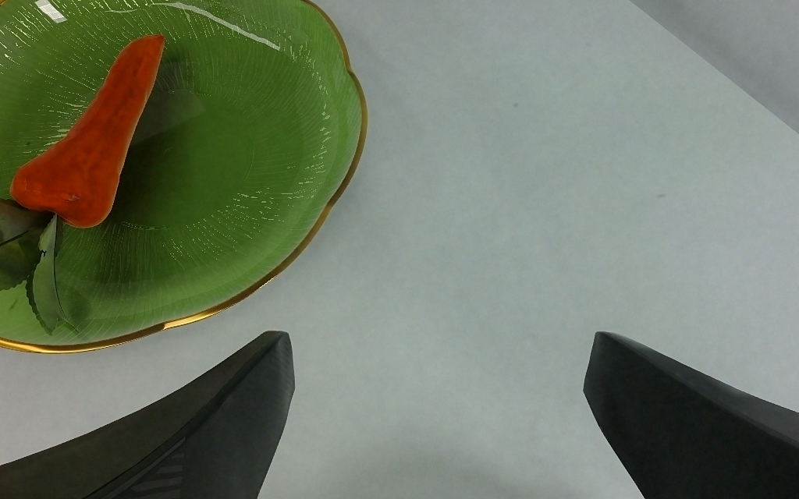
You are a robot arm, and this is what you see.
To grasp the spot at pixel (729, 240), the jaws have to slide right.
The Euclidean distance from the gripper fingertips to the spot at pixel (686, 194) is 23 centimetres.
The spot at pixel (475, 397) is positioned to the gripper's right.
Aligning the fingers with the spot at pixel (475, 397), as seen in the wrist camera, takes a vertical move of 7 centimetres down.
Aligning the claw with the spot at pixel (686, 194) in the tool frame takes 18 centimetres right and 2 centimetres up.
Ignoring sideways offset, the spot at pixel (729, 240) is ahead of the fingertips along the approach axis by 13 centimetres.
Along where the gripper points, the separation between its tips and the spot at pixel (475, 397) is 7 centimetres.
